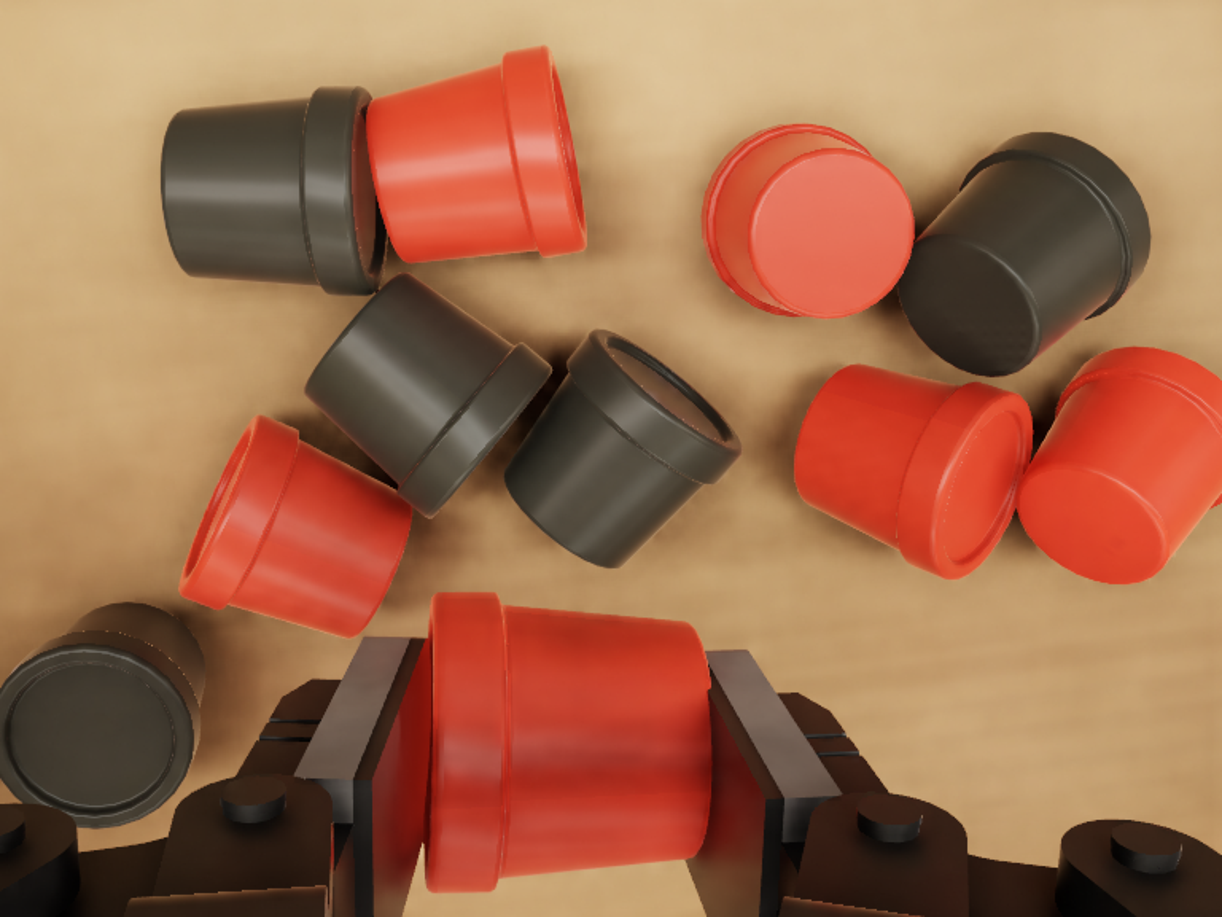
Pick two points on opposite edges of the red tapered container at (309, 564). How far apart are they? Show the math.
Real size ~ 2.6 cm
Edges: (268, 615), (335, 458)
Size in pixels = sqrt((335 - 268)**2 + (615 - 458)**2) = 171 px
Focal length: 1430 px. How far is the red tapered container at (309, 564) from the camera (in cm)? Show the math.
Depth = focal length * real size / size in pixels = 1430 * 2.6 / 171 = 21.7 cm
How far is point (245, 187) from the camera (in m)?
0.20
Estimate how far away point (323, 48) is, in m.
0.22
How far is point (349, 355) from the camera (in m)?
0.20
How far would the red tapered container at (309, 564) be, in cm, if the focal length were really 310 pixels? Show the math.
Depth = focal length * real size / size in pixels = 310 * 2.6 / 171 = 4.7 cm
